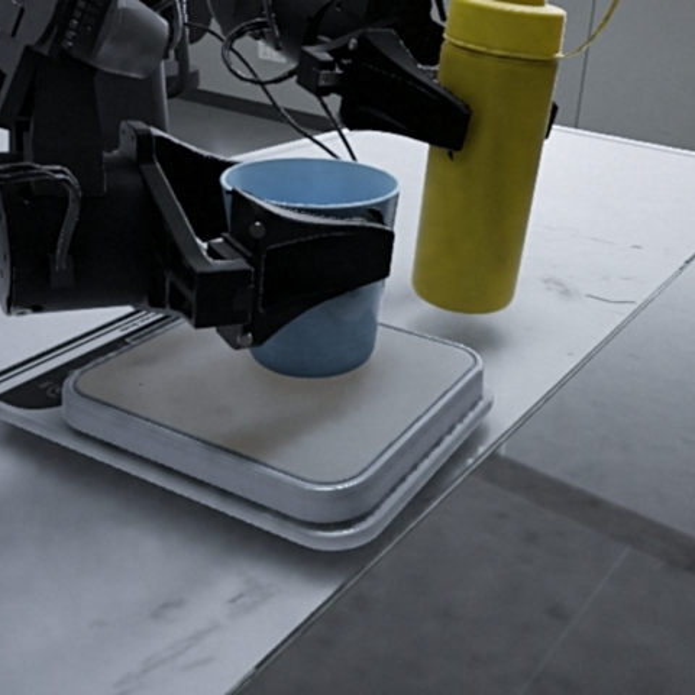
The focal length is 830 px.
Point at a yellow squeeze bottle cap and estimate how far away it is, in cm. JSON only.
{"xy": [545, 35], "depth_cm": 40.5}
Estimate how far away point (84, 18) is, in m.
0.234
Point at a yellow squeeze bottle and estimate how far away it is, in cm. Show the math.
Position in the image: (485, 246)
Edge pixels: (456, 312), (500, 55)
Size in pixels = √((500 - 456)² + (312 - 55)²) = 261 px
Real size ≈ 14.0 cm
Depth = focal length · real size / size in pixels = 830 · 14.0 / 261 = 44.5 cm
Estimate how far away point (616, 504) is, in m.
0.206
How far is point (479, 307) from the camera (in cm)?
47.0
